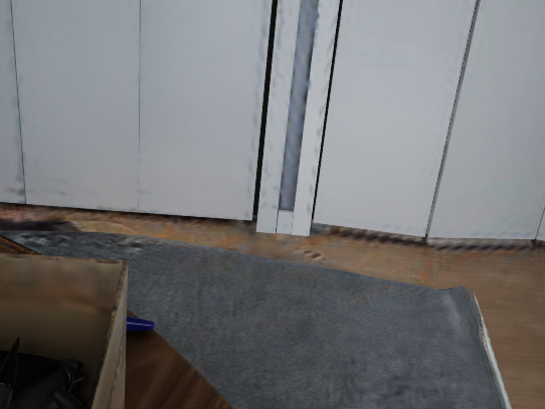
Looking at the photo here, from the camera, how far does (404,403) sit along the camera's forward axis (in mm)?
1148

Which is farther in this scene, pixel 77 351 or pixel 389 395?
pixel 389 395

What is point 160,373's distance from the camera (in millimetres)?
434

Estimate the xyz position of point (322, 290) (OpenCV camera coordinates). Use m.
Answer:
(0.093, 0.162, 1.417)

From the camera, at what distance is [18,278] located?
341 mm

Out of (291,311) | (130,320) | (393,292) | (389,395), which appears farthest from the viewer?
(393,292)

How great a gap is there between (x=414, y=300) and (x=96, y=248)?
0.62 meters

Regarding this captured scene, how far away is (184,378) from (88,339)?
0.294 ft

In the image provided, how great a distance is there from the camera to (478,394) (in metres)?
1.20

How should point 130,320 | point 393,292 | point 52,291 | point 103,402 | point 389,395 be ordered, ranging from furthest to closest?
point 393,292 > point 389,395 > point 130,320 > point 52,291 > point 103,402

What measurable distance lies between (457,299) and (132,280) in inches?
24.99

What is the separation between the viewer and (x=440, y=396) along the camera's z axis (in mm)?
1173

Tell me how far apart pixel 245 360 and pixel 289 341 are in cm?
9.5

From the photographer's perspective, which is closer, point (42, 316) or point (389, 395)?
point (42, 316)

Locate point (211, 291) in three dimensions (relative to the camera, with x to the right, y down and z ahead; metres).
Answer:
(-0.108, 0.156, 1.351)

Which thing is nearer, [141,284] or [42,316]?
[42,316]

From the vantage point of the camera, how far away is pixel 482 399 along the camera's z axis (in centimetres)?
119.8

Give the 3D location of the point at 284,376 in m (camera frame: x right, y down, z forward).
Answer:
(0.018, 0.265, 1.166)

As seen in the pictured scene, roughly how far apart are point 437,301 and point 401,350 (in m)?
0.21

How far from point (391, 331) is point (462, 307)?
0.21 meters

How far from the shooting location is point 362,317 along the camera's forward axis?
1.36 meters

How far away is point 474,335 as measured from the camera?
139.5 centimetres

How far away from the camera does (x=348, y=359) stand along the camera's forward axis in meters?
1.24
